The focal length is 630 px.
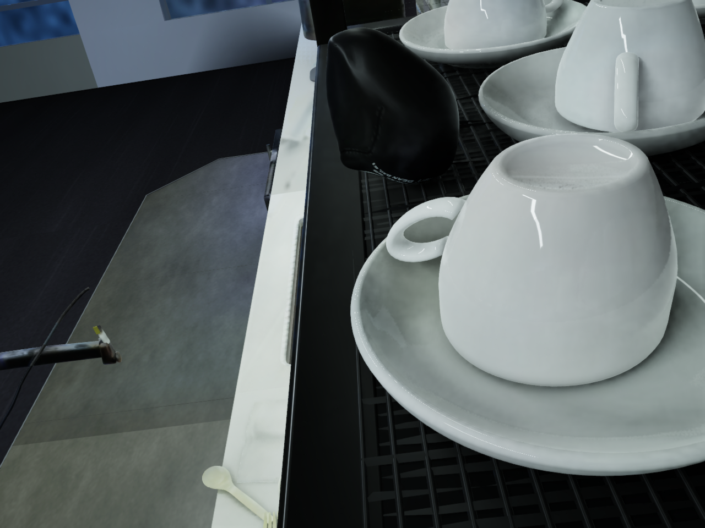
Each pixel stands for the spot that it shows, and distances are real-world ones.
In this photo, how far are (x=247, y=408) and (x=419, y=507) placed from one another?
0.997m

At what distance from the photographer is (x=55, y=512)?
2.048 m

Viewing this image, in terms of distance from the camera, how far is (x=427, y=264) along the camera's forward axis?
0.673ft

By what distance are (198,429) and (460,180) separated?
2.167 m

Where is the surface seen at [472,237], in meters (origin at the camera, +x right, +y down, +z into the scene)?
(0.030, -0.006, 0.157)

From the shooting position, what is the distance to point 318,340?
0.657 feet

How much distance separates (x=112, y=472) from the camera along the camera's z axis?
2155 millimetres

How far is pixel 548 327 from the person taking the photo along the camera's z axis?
0.486 ft

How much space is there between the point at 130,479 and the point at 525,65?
84.00 inches

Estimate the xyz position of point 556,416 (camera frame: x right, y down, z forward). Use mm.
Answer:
(48, 36, 150)

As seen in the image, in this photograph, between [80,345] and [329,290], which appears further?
[80,345]

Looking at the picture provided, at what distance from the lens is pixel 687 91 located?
10.30 inches

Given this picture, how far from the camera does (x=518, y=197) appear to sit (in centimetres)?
14.7

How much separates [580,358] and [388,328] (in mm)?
52

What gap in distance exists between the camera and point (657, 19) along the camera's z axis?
0.254 meters

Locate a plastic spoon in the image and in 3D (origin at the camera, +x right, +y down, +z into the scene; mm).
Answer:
(210, 476), at (-222, 330, 986)

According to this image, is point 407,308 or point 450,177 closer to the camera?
point 407,308

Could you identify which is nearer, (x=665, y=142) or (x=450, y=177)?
(x=665, y=142)
